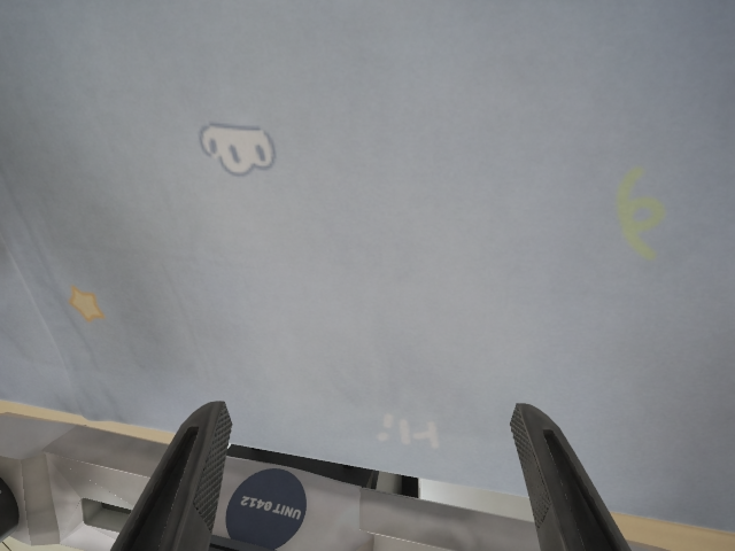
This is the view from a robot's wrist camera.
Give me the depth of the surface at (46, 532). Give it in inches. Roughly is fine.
23 inches.
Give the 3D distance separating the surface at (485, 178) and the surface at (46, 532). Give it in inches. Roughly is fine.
24 inches.
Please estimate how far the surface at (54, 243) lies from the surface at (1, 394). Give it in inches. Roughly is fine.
10 inches.
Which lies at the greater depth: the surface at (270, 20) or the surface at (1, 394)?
The surface at (1, 394).
